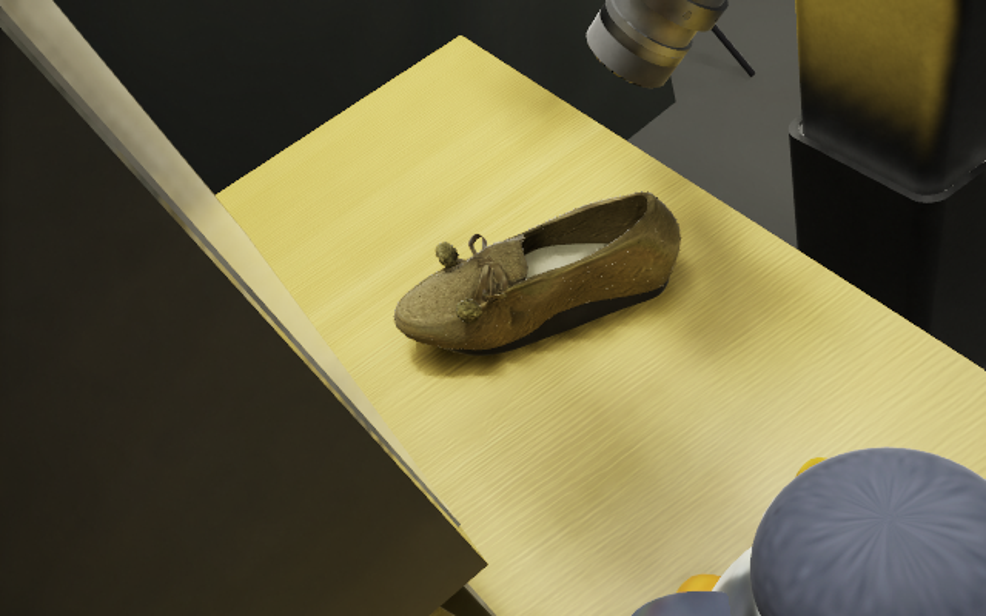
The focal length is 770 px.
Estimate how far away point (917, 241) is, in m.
0.634
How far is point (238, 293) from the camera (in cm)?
24.1
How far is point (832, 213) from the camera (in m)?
0.712
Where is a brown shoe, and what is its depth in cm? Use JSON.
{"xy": [641, 239], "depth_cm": 57.1}
